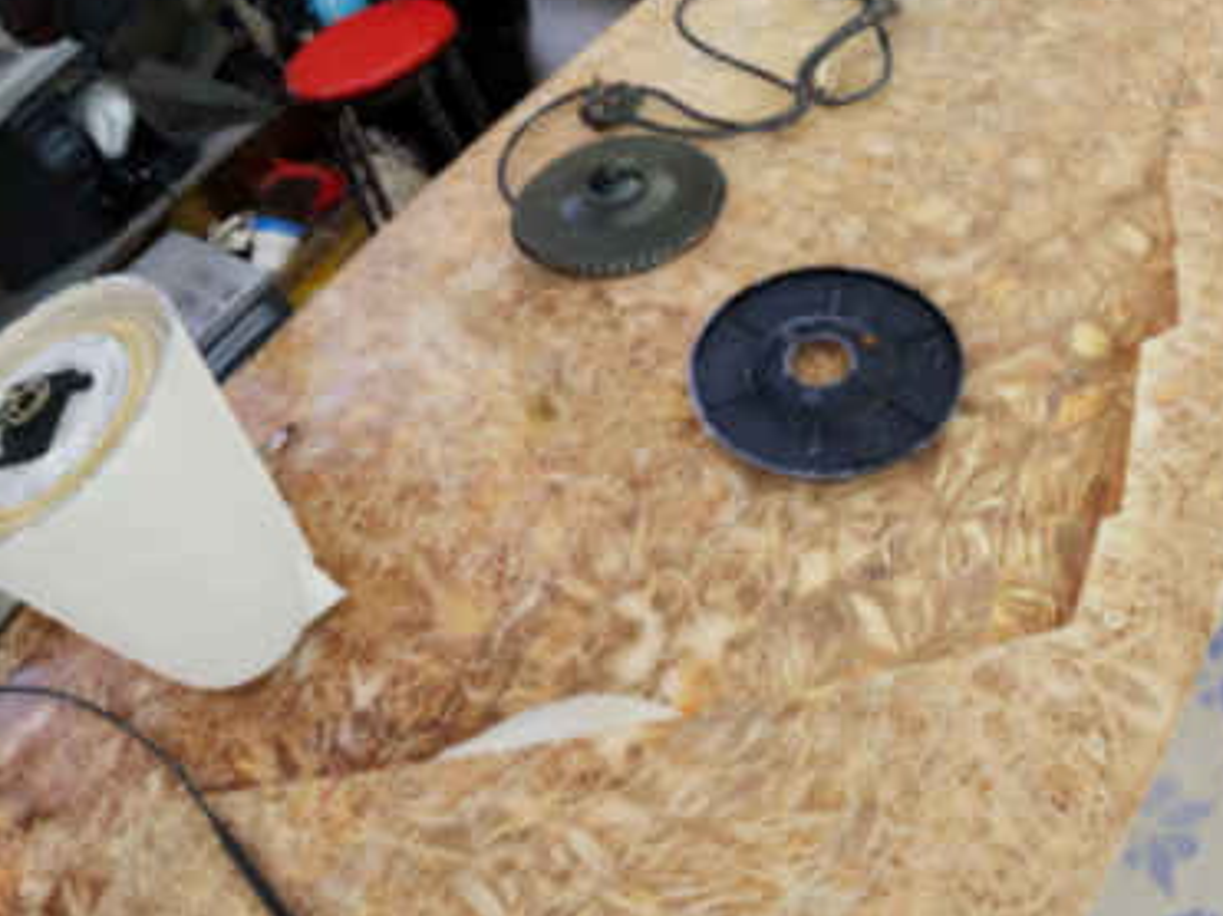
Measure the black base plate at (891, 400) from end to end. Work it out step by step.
Physical span: about 16.4 cm
Edge pixels: (688, 373), (965, 373)
Span in pixels = 965 - 688 = 277 px
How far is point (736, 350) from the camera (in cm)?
57.9
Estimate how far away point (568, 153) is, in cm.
71.5
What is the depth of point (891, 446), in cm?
51.5
